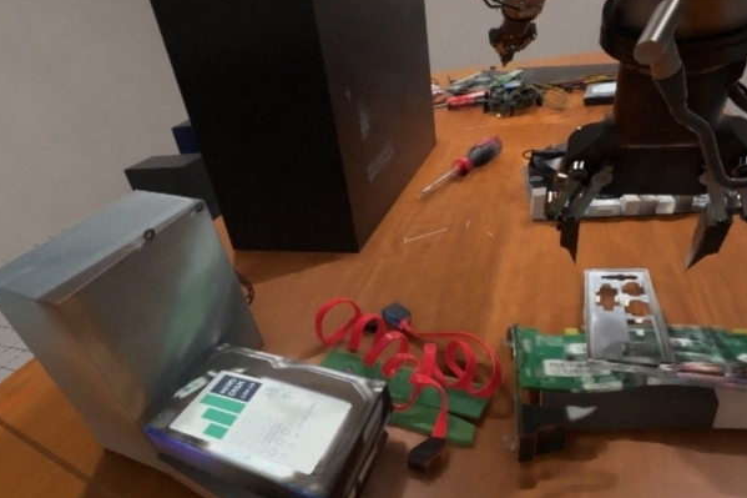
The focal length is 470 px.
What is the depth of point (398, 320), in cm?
41.7
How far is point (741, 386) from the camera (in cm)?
26.4
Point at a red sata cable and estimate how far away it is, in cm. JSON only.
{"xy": [435, 451], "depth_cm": 29.7}
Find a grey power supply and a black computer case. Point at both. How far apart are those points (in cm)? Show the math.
Grey power supply: at (115, 323), depth ≈ 28.9 cm
Black computer case: at (312, 131), depth ≈ 49.7 cm
Difference in the image plane ≈ 21.6 cm
Depth difference = 49.7 - 28.9 = 20.8 cm
Distance = √(difference in the image plane² + depth difference²) = √(21.6² + 20.8²) = 30.0 cm
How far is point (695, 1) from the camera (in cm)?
18.0
